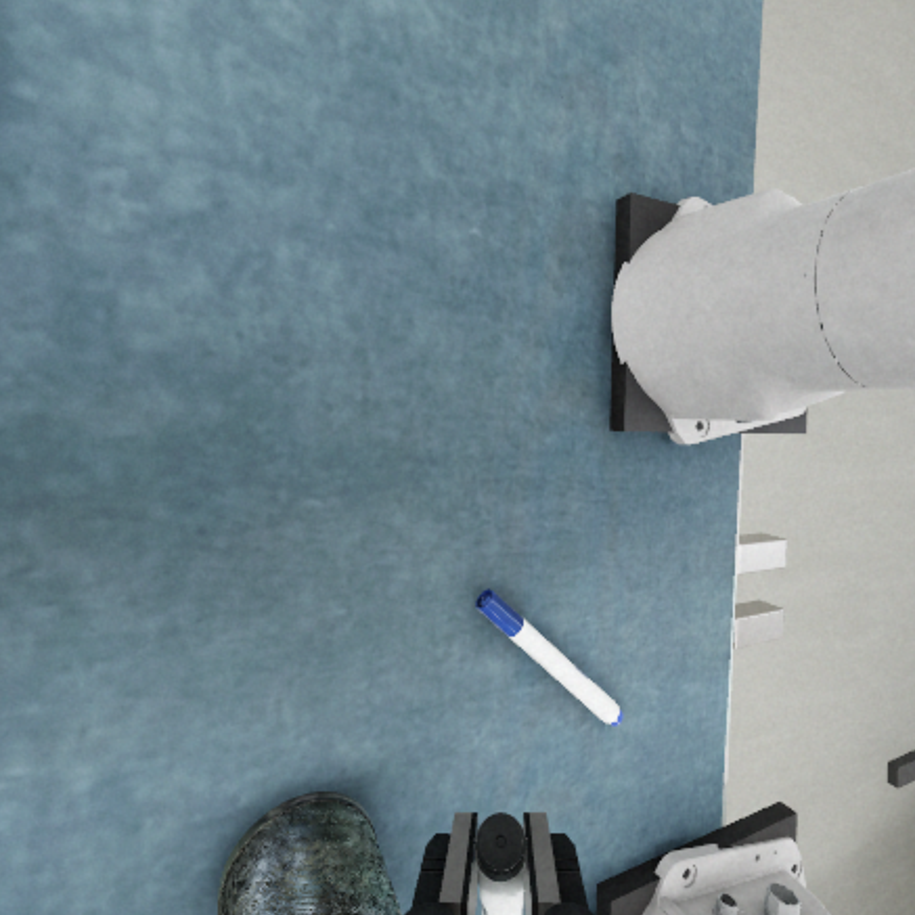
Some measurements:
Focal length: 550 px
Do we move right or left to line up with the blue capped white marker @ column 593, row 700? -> Right
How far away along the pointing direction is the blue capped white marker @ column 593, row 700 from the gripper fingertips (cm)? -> 23.8 cm
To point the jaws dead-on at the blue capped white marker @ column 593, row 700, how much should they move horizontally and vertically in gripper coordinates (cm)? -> 6.3 cm to the right, 4.8 cm down
